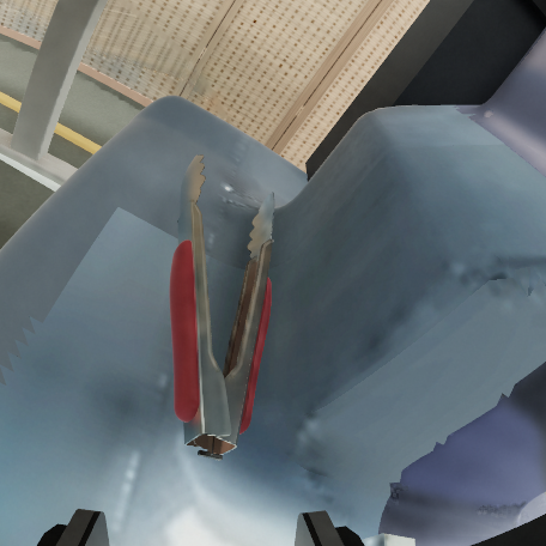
range to the spot at (x=71, y=12)	533 millimetres
the spot at (x=438, y=52) depth	318 millimetres
the spot at (x=514, y=139)-to-spot at (x=405, y=89) depth gap	117 millimetres
distance from camera to the spot at (x=534, y=444)	205 millimetres
distant one of the spot at (x=237, y=83), the spot at (x=509, y=449)	The spot at (x=237, y=83)
distance the spot at (x=237, y=83) to the spot at (x=71, y=12)	745 millimetres
the spot at (x=509, y=449) distance from the spot at (x=405, y=89)	322 millimetres
